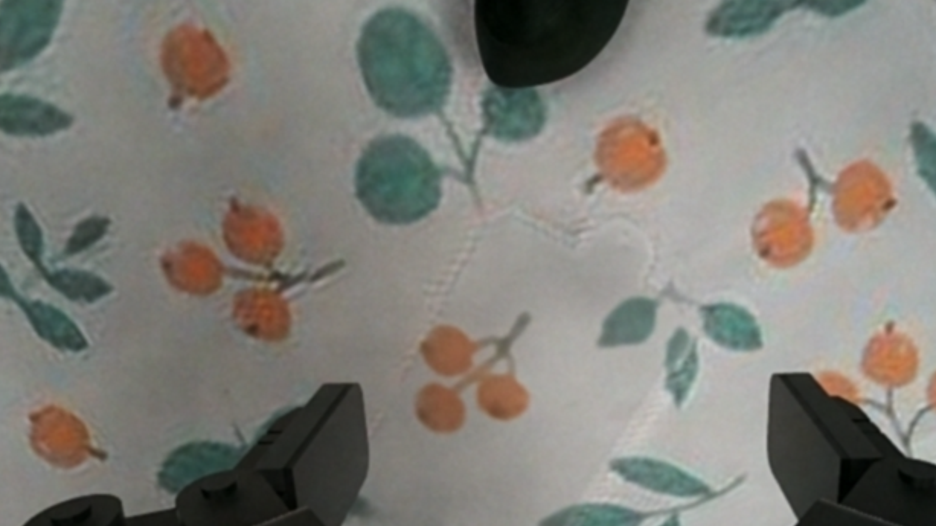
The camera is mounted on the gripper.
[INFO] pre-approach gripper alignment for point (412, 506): 0.058 meters to the left and 0.088 meters down.
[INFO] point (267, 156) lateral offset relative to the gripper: 0.103 meters to the left.
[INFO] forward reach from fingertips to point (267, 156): 0.097 meters.
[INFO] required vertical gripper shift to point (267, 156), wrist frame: 0.046 meters up.
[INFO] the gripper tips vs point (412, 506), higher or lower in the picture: Higher.
